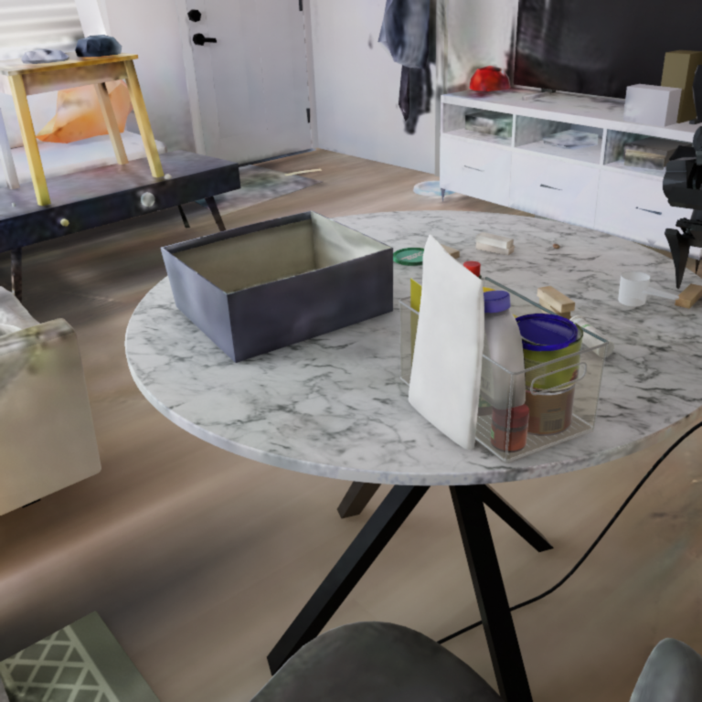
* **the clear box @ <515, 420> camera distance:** 886 mm
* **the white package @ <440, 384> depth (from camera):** 956 mm
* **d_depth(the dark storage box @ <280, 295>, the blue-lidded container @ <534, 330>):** 231 mm
